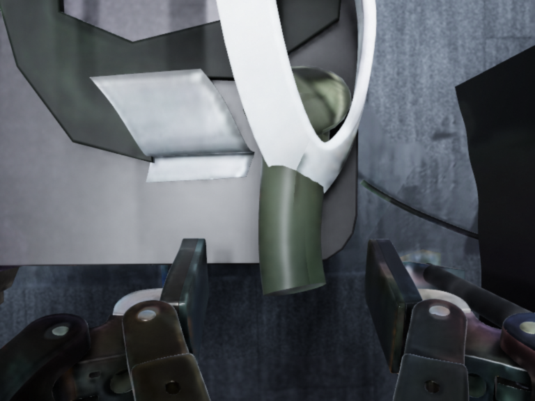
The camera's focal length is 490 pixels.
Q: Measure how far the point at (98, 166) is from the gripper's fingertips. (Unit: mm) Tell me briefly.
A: The point at (98, 166) lies roughly 88 mm from the fingertips.
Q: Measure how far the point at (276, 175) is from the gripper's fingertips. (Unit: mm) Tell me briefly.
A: The point at (276, 175) lies roughly 31 mm from the fingertips.
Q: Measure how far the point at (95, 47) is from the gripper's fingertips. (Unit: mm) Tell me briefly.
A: The point at (95, 47) lies roughly 111 mm from the fingertips.
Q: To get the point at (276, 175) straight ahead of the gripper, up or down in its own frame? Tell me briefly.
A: You'd move up.
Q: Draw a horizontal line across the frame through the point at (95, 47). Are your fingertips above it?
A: No.
